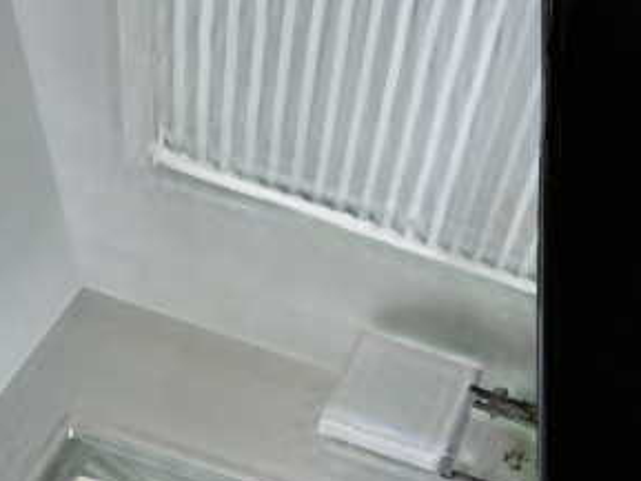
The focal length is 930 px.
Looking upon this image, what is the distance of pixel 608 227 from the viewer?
0.543 feet

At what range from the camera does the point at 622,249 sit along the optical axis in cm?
16.5

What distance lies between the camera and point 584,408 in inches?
6.37

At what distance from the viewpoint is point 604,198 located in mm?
167

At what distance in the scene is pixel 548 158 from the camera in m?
0.14

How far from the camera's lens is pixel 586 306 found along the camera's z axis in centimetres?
16.2

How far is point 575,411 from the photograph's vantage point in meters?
0.16

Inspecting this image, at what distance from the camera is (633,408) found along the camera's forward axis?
6.47 inches

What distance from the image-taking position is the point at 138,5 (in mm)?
1975
